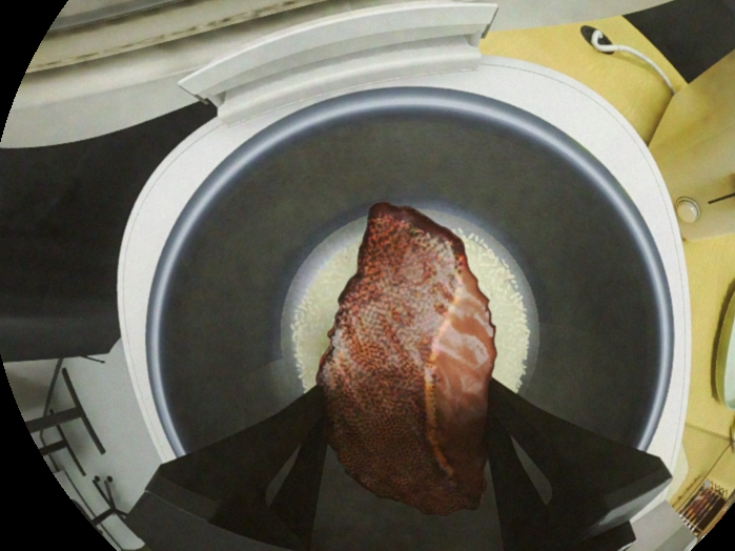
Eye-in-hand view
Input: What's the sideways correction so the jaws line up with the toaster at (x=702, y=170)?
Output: From here, 10.6 inches right.
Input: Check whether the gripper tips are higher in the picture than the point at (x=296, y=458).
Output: Yes.
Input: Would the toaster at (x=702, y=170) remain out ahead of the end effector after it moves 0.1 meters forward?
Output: No
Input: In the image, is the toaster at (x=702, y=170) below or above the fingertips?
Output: The toaster at (x=702, y=170) appears above the fingertips in the image.
